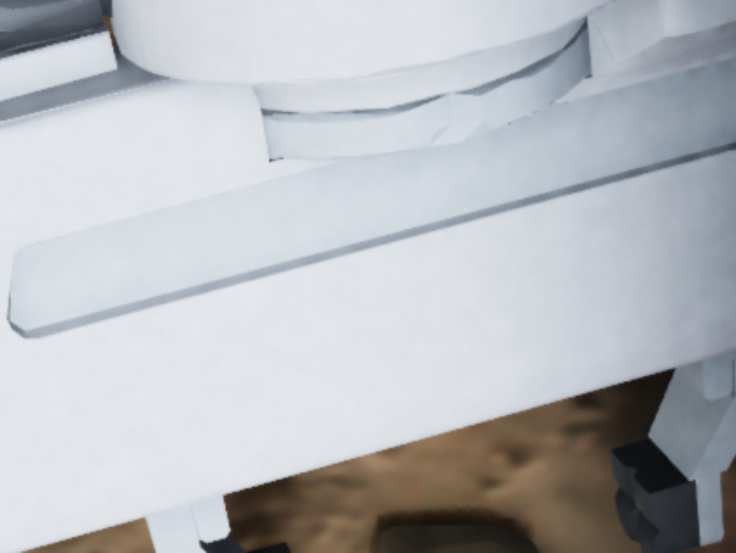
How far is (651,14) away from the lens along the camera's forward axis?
0.254 meters

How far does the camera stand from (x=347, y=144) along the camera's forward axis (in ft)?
0.808

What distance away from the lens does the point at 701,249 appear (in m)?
0.282

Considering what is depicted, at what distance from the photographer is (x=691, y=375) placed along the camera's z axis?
0.307 metres

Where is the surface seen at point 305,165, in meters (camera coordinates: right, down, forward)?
(-0.010, -0.017, 0.256)

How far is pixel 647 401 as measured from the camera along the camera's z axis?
37.8 centimetres

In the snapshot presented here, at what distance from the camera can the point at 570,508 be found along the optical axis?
0.354 metres

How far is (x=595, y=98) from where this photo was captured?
0.268m

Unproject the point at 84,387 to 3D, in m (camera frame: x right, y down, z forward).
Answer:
(-0.046, 0.018, 0.259)

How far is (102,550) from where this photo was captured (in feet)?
1.142

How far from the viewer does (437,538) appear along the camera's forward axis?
1.124 feet

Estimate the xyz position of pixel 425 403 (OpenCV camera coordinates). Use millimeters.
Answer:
(10, 22, 278)
